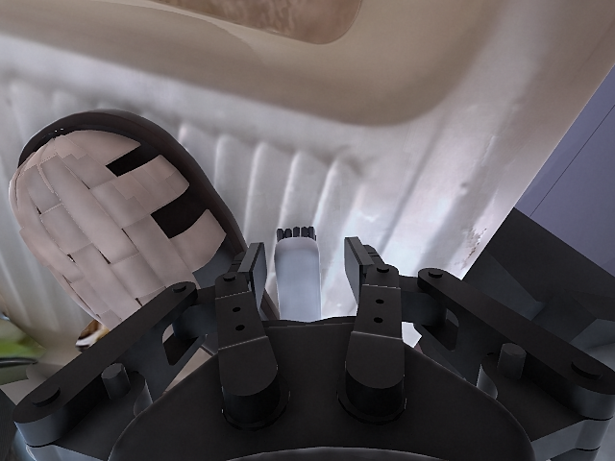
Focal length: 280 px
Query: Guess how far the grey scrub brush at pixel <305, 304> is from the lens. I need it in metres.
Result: 0.168 metres
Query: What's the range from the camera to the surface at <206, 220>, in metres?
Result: 0.149 metres
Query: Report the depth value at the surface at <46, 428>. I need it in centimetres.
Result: 5.9 centimetres
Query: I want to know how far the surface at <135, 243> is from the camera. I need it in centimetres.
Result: 12.3 centimetres
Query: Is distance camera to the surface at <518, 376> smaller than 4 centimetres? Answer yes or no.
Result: no
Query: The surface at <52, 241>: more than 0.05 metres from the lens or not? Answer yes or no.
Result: yes
